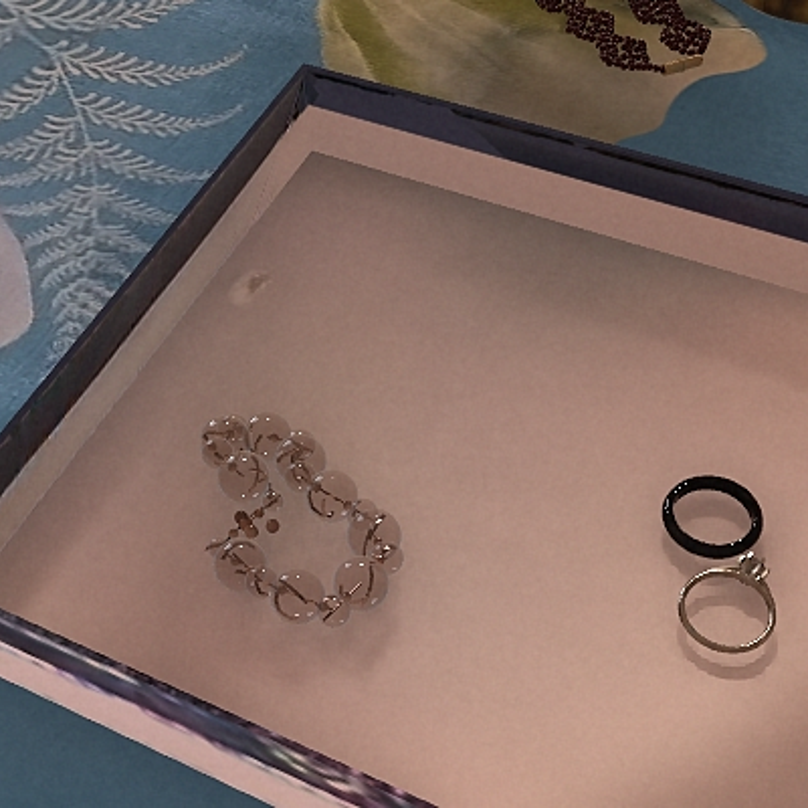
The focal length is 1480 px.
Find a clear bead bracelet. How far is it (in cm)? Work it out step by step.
Location: (243, 477)
Endpoints: (199, 442), (367, 609)
Apparent span = √((367 - 199)² + (609 - 442)²) = 237 px
Actual span ≈ 5.5 cm
Depth = focal length · actual span / apparent span = 1480 · 5.5 / 237 = 34.3 cm
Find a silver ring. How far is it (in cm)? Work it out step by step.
Location: (756, 568)
Endpoints: (685, 628), (771, 592)
Apparent span = √((771 - 685)² + (628 - 592)²) = 93 px
Actual span ≈ 2.1 cm
Depth = focal length · actual span / apparent span = 1480 · 2.1 / 93 = 33.4 cm
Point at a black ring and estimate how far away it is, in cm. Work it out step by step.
Location: (673, 532)
Endpoints: (662, 517), (763, 517)
Apparent span = 763 - 662 = 101 px
Actual span ≈ 2.2 cm
Depth = focal length · actual span / apparent span = 1480 · 2.2 / 101 = 32.2 cm
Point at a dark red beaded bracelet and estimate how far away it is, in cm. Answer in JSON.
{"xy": [675, 43], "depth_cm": 45.3}
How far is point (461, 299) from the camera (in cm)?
39.1
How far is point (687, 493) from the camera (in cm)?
34.5
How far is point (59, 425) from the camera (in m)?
0.354
